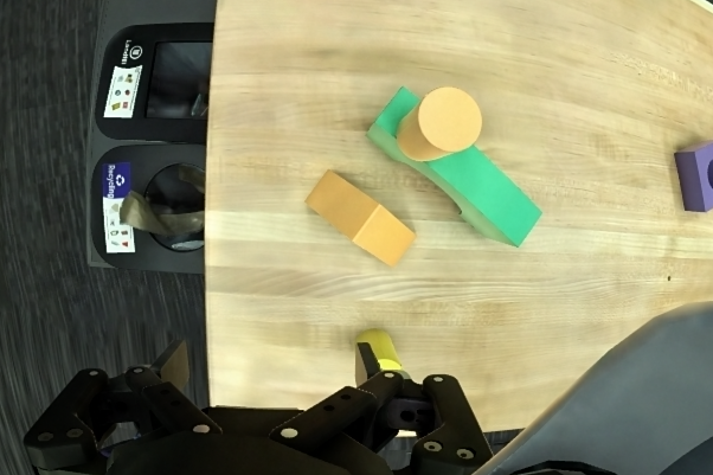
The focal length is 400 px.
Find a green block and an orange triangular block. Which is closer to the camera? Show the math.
Green block: at (500, 207), depth ≈ 28.5 cm
Orange triangular block: at (373, 232), depth ≈ 32.5 cm
Depths: 28.5 < 32.5
Closer to the camera: green block
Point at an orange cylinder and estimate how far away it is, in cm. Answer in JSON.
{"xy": [437, 121], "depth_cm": 20.6}
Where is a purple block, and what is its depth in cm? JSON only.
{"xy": [695, 173], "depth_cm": 30.4}
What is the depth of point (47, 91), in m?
1.337
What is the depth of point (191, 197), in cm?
105.5
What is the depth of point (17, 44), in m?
1.314
